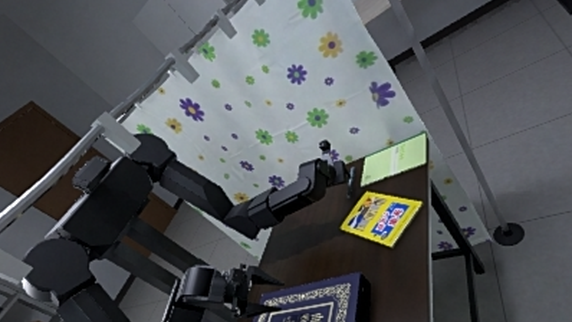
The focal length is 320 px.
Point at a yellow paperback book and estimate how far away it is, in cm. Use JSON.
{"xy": [388, 217], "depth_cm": 86.5}
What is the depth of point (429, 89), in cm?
258.9
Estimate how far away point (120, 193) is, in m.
0.86
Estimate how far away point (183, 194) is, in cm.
98.6
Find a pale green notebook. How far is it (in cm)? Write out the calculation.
Position in the image: (387, 164)
Opposite edges: (363, 172), (426, 146)
Size in the image = sqrt((426 - 363)**2 + (172 - 146)**2) = 68 px
Real size ~ 21.1 cm
Distance = focal length * real size / size in the image = 320 * 21.1 / 68 = 99.3 cm
